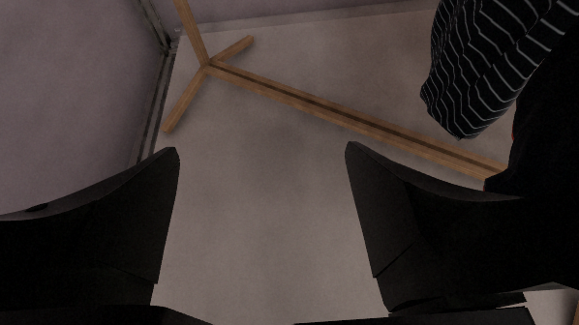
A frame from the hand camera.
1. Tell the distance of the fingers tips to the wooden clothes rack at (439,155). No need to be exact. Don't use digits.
thirteen inches
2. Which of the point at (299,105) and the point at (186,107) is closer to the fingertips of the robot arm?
the point at (299,105)
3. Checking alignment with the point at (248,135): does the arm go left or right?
left
